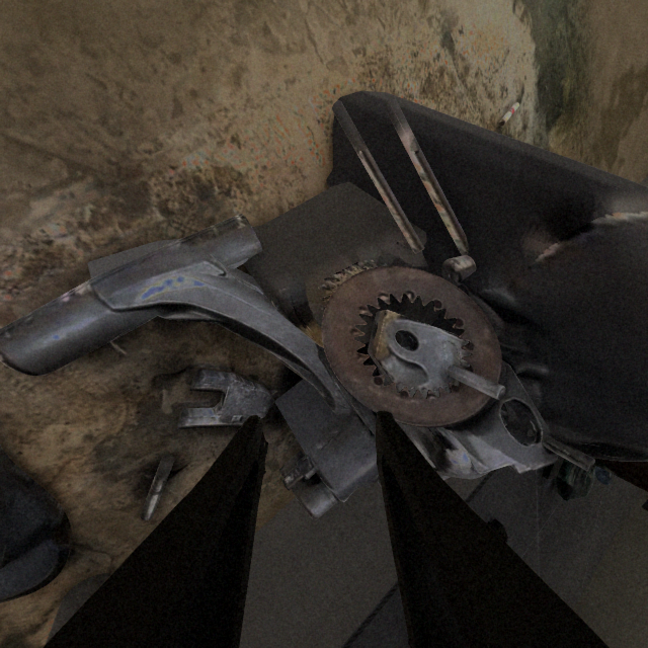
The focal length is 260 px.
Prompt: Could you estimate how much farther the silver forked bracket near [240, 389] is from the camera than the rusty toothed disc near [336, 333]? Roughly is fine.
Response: 15 cm.

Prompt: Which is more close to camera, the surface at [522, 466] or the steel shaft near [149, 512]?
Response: The surface at [522, 466].

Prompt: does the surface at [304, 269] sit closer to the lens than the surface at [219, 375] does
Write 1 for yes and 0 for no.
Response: 1

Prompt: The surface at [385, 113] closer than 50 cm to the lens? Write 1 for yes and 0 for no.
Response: 1

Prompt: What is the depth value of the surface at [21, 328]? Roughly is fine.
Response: 18 cm.

